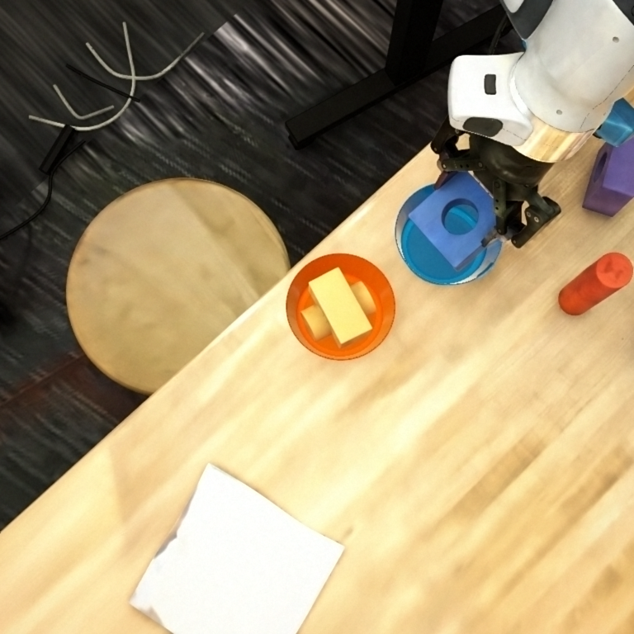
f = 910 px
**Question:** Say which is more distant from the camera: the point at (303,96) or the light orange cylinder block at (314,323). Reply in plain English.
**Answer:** The point at (303,96) is more distant.

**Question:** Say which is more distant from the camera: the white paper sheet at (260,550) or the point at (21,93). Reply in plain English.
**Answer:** The point at (21,93) is more distant.

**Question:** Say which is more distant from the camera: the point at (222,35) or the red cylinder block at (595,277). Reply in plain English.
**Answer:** The point at (222,35) is more distant.

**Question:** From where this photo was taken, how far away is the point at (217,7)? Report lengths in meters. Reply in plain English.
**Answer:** About 2.20m.

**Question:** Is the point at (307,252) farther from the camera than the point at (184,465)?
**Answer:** yes

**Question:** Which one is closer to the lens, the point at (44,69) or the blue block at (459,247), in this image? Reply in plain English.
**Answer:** The blue block at (459,247), it seems.

